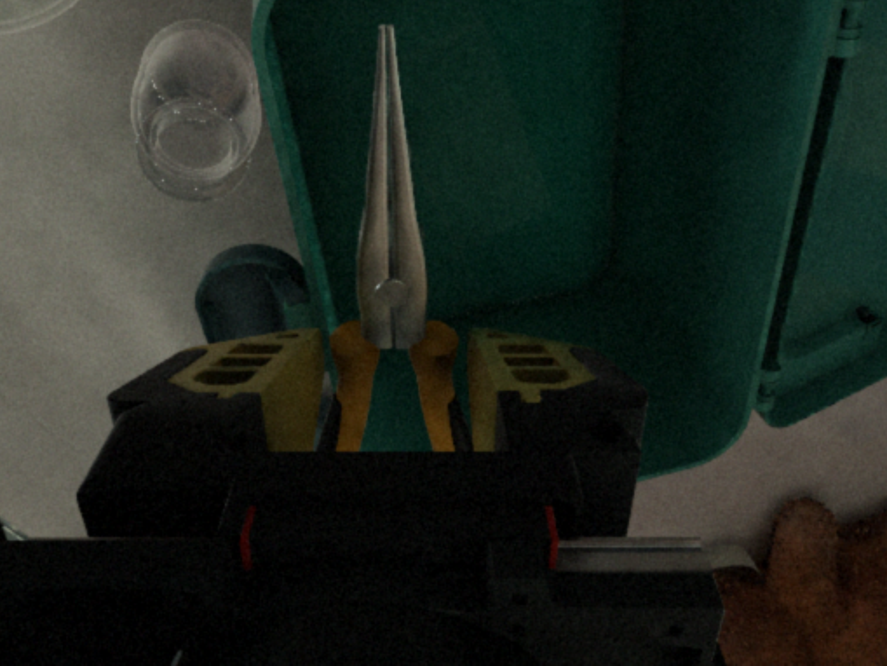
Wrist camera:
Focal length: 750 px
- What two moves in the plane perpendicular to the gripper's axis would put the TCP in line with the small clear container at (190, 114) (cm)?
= left 6.3 and up 4.3
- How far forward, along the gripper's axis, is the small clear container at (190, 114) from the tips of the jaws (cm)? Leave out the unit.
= 6.2
